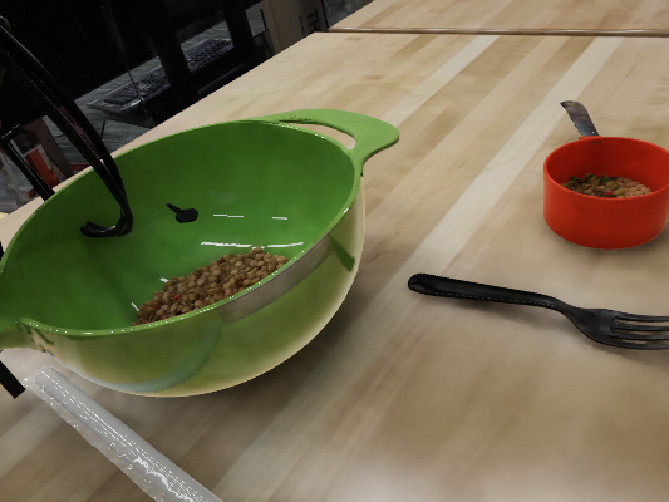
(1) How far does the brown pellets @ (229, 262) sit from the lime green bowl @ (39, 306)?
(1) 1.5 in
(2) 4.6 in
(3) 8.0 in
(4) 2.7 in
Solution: 2
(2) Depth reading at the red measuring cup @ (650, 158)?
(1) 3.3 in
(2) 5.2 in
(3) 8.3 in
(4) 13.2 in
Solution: 4
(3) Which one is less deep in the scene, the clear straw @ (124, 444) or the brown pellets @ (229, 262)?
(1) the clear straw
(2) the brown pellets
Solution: 1
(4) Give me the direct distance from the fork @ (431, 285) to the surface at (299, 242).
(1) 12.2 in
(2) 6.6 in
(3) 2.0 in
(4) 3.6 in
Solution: 4
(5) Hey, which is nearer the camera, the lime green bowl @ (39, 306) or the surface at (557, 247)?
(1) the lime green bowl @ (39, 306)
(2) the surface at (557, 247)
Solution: 1
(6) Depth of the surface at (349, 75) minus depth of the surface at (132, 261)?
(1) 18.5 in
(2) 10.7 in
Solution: 2
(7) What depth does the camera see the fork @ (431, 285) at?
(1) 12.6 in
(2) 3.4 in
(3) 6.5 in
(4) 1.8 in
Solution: 1
